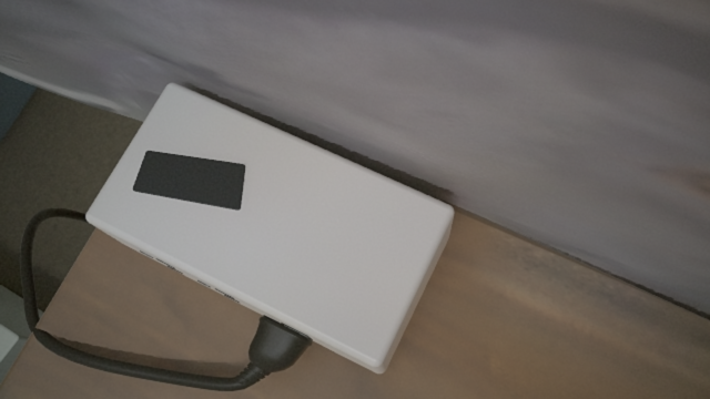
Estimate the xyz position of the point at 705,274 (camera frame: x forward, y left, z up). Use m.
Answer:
(0.259, -0.131, -0.028)

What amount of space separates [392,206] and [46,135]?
1227 millimetres

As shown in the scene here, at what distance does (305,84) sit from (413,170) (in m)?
0.079

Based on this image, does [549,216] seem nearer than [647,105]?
No

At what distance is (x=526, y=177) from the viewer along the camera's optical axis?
0.251m

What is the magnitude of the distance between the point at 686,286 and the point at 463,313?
9.3 cm

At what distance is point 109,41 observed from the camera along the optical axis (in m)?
0.304

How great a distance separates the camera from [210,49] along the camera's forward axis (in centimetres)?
24.9

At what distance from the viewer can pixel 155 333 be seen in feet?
1.047

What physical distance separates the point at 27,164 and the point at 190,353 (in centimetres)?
115.5

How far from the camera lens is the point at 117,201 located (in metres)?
0.289

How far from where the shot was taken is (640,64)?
0.154 m

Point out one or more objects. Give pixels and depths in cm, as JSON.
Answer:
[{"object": "white box", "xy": [369, 235], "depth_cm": 27.6}]

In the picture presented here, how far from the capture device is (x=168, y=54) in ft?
0.945

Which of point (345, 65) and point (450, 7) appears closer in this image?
point (450, 7)

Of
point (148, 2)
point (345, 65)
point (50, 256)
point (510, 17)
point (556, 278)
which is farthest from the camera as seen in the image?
point (50, 256)

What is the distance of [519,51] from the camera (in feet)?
0.566

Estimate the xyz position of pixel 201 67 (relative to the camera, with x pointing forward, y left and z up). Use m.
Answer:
(0.282, 0.063, 0.054)
